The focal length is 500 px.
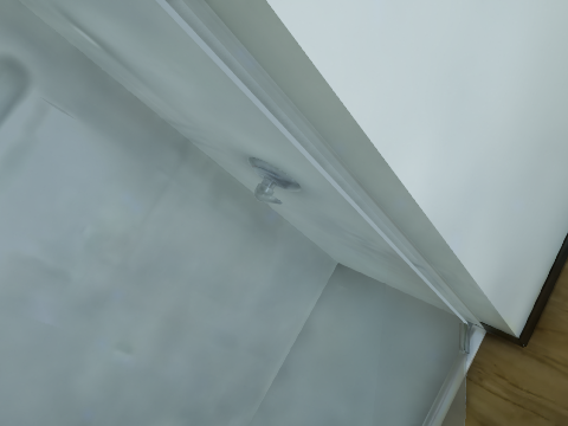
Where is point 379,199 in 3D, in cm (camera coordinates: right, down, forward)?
(21.5, -3.1, 112.8)

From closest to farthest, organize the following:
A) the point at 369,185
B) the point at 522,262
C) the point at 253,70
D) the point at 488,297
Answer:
the point at 253,70 < the point at 369,185 < the point at 488,297 < the point at 522,262

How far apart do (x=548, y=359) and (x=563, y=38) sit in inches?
43.34

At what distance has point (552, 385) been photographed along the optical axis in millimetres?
1738

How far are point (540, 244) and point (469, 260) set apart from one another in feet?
1.705

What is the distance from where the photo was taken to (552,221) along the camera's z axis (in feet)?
5.464

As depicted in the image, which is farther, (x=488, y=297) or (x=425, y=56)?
(x=488, y=297)

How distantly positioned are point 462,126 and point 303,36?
51.6cm

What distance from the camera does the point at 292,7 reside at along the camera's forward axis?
65.0 centimetres

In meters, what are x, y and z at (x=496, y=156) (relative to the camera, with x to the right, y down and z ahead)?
(0.515, -0.136, 1.216)

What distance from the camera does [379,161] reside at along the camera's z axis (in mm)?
914

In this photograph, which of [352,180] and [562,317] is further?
[562,317]

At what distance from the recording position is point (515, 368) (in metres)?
1.821

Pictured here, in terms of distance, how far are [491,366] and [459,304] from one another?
0.313 m

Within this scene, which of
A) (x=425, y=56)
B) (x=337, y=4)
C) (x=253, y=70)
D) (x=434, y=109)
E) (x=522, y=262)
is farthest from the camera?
(x=522, y=262)

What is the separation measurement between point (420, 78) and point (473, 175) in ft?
1.181

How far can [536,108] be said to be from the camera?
130.6 centimetres

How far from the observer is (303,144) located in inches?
41.73

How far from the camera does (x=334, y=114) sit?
0.826 meters

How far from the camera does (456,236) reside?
1183 mm

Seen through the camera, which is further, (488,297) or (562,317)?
(562,317)

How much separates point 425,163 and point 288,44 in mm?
429

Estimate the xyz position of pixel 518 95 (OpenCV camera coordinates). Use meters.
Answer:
(0.566, -0.283, 1.207)
